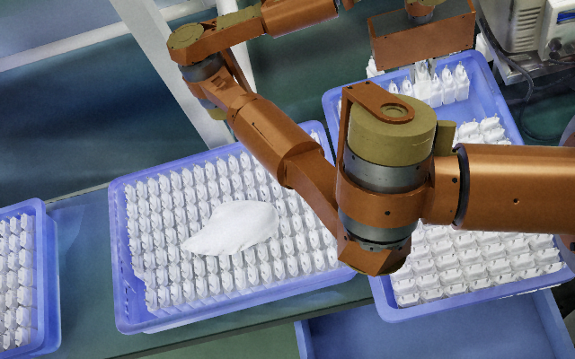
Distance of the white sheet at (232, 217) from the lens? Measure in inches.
About 41.4in.
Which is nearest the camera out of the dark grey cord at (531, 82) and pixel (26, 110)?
The dark grey cord at (531, 82), by the look of it.
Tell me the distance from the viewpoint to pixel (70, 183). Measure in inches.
Close to 51.8in.
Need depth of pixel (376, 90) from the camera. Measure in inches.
Its depth is about 20.6in.
